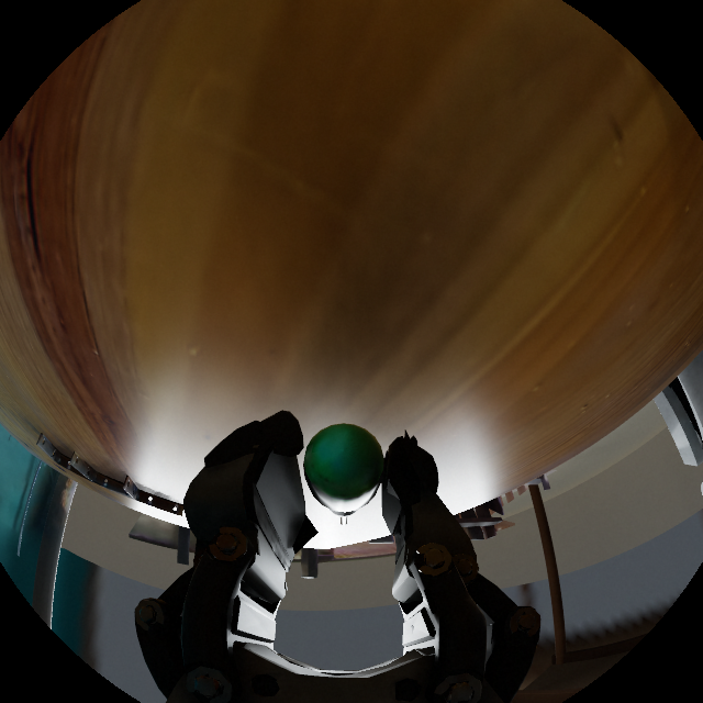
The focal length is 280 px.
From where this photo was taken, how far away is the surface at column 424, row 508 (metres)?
0.072
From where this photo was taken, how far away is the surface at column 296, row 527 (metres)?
0.086
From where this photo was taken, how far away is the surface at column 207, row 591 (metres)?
0.035
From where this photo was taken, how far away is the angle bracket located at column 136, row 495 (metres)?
0.225
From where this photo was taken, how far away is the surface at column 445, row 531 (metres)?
0.065
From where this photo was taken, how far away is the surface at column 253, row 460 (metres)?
0.062
